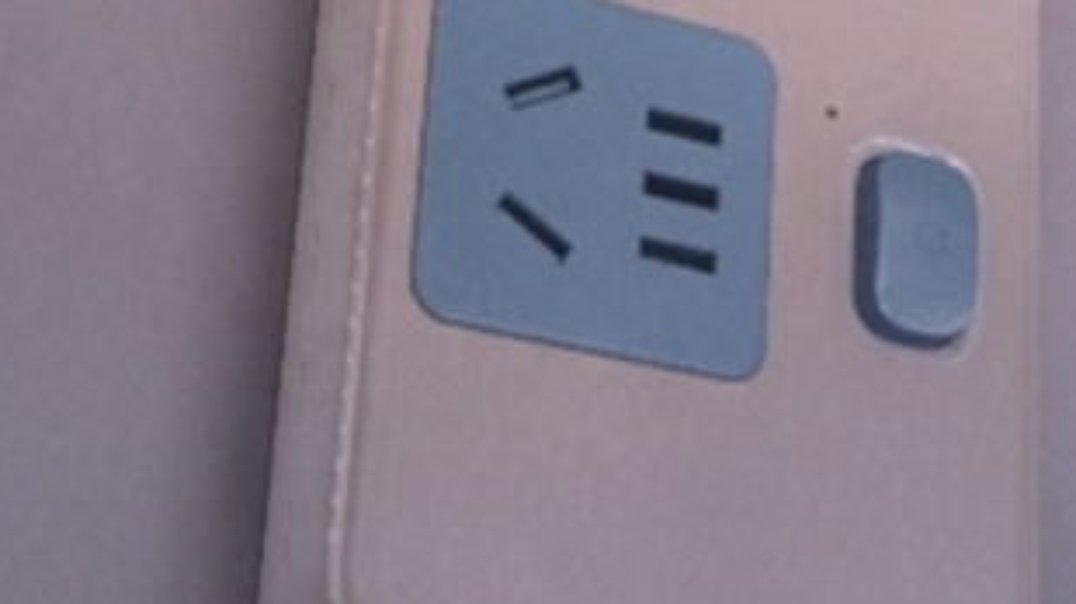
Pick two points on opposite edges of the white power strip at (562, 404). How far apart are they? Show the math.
Actual span ≈ 7.3 cm
Edge pixels: (275, 404), (1037, 404)
Span in the image = 1037 - 275 = 762 px
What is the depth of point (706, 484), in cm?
16.1
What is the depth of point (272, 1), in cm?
18.8
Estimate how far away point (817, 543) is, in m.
0.163
